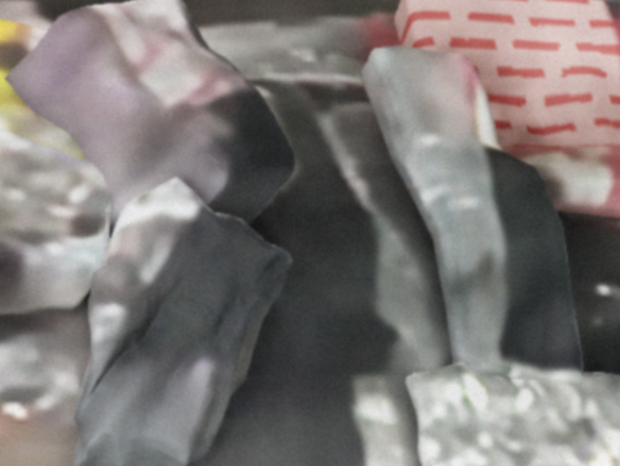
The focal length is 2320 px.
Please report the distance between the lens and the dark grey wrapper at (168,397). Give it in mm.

975 millimeters

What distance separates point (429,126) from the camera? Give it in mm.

1073 millimeters

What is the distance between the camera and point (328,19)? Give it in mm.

1189 millimeters

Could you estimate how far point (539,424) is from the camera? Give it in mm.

1032 millimeters

